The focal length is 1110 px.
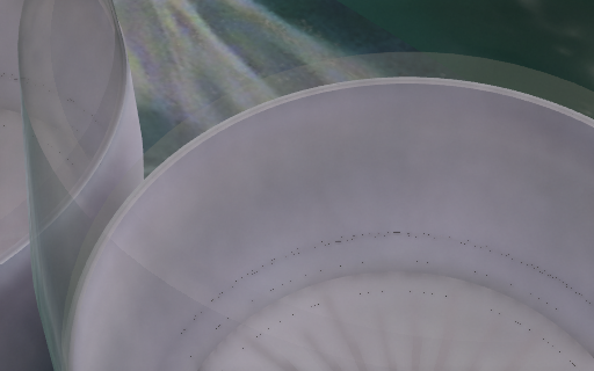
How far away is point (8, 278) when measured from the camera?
0.270m

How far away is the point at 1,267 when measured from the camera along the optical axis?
0.872 feet

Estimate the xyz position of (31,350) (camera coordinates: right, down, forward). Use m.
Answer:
(-0.071, 0.044, 0.296)

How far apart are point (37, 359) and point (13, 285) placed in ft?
0.119

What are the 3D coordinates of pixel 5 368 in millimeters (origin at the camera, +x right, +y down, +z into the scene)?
(-77, 48, 292)

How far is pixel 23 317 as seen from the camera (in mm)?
284

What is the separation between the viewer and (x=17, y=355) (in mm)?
292

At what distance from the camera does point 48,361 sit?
0.307 meters

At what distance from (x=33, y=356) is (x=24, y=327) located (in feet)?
0.049

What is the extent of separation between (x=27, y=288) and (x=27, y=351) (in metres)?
0.025

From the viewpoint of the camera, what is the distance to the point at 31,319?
287mm

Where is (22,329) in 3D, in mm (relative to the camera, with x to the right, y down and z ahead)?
(-71, 37, 287)

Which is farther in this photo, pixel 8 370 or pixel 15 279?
pixel 8 370

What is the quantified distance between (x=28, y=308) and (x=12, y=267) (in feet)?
0.061

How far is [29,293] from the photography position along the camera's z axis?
28.0 cm

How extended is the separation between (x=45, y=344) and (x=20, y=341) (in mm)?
12

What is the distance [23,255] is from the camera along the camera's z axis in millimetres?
270

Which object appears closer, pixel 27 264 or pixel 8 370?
pixel 27 264

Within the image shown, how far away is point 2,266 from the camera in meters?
0.266

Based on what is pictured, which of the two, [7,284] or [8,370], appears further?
[8,370]
